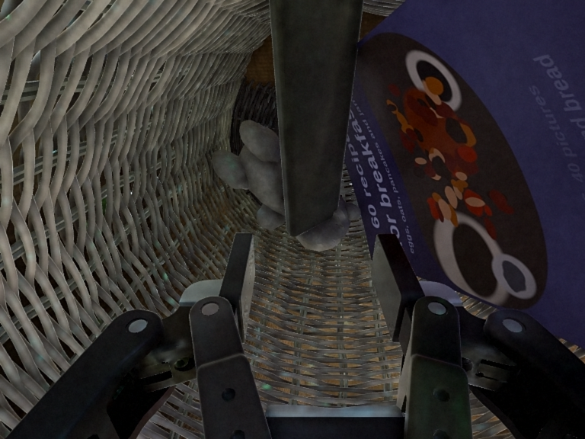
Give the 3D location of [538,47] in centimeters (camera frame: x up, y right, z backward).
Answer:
(4.5, 6.4, -9.1)

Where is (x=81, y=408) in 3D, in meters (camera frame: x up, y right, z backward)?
(-0.040, -0.044, -0.074)

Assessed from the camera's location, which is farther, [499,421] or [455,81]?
[499,421]

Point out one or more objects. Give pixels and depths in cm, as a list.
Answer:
- gray plush toy (260, 147): 24.0 cm
- gray wicker basket (179, 57): 15.5 cm

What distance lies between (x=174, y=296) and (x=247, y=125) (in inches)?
4.87

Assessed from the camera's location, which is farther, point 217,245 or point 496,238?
point 217,245

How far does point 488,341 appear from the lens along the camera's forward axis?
0.311 ft

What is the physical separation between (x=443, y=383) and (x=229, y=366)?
0.046 metres

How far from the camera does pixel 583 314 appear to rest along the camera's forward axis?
142mm

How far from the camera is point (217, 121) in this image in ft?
0.871

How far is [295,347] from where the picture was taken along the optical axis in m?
0.252

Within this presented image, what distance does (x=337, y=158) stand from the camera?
0.738 feet

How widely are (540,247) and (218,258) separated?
0.201 m

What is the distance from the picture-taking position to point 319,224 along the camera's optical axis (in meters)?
0.274

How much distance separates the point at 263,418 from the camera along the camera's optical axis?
6.8 cm

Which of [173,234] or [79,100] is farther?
[173,234]

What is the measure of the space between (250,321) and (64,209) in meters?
0.149

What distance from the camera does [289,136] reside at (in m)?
0.189
